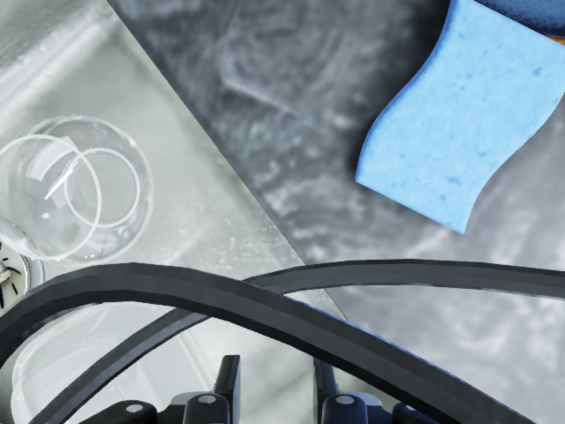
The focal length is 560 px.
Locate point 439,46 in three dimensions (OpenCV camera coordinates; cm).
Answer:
(8.1, -8.6, 29.0)

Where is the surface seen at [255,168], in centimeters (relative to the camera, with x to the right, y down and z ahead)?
(-1.6, -2.6, 33.5)

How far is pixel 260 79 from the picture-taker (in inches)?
13.04

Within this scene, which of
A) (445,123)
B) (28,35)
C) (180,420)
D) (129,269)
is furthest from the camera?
(28,35)

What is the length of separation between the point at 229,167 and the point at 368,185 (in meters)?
0.177

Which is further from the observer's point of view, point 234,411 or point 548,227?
point 548,227

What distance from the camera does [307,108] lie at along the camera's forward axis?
331mm

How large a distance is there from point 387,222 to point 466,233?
48mm

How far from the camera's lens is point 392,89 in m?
0.329

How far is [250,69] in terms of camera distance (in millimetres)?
331

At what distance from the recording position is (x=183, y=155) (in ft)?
1.553

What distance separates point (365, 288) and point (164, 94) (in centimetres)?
24.3

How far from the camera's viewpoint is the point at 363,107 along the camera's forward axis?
330 millimetres

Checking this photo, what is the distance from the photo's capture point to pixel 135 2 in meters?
0.331

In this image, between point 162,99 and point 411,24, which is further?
point 162,99

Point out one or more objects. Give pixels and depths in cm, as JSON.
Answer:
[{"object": "blue sponge", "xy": [471, 63], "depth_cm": 28.8}, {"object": "clear round container", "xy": [94, 172], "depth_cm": 38.1}]

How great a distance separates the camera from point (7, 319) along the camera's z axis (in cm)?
8.0

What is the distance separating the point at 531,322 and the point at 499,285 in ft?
0.851
